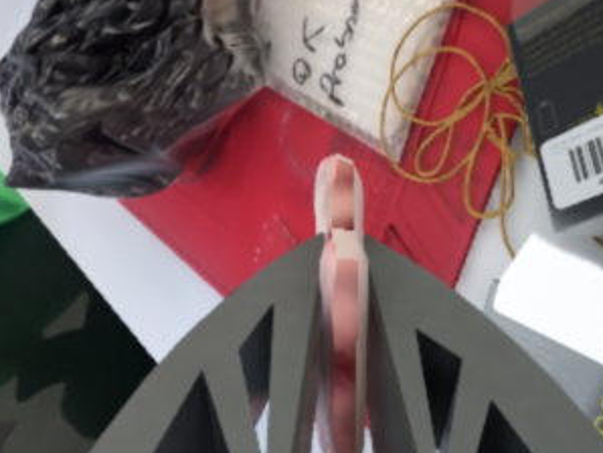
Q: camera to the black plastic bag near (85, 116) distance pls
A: 43.2 cm.
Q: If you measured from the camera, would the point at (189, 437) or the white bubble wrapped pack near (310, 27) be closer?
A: The point at (189, 437).
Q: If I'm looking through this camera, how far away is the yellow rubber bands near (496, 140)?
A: 34.2 cm.
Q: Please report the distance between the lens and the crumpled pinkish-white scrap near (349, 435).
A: 8.0 cm.
